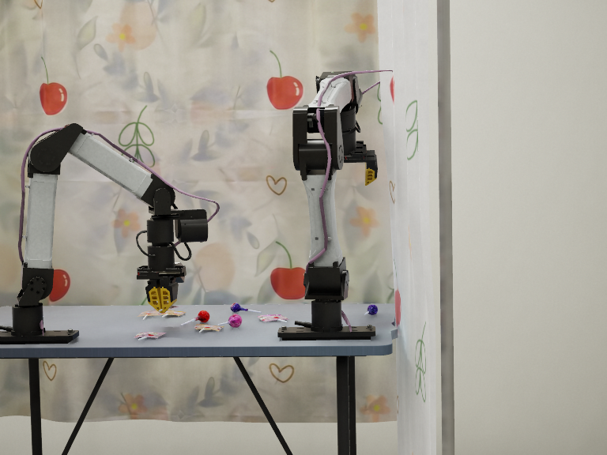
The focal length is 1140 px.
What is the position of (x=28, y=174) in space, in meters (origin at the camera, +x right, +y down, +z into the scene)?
(-0.570, -0.109, 2.373)

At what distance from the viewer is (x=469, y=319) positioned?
3.73 meters

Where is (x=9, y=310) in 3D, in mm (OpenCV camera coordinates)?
(-728, 206, 2829)

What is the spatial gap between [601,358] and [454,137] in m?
0.87

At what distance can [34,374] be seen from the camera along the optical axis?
9.230 ft

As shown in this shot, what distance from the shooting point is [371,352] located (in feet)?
7.37

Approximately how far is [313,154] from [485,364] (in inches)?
67.13

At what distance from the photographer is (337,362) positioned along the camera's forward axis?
92.10 inches

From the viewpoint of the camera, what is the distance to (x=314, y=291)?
2.35 m

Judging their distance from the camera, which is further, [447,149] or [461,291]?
[461,291]

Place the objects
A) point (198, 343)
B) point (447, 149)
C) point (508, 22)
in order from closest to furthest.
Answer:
1. point (447, 149)
2. point (198, 343)
3. point (508, 22)

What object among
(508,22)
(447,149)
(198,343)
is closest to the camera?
(447,149)

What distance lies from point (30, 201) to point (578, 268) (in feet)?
6.57

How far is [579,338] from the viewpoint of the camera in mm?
3725

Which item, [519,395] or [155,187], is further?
[519,395]

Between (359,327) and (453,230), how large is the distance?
1.41 meters

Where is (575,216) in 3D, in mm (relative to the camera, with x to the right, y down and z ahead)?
(880, -34, 3696)

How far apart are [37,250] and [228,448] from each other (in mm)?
1636

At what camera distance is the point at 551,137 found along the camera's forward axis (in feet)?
12.07

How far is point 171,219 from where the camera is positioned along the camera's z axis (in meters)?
2.42

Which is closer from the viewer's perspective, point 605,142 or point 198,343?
point 198,343

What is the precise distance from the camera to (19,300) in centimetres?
232.7

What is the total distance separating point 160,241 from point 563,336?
1.77 meters
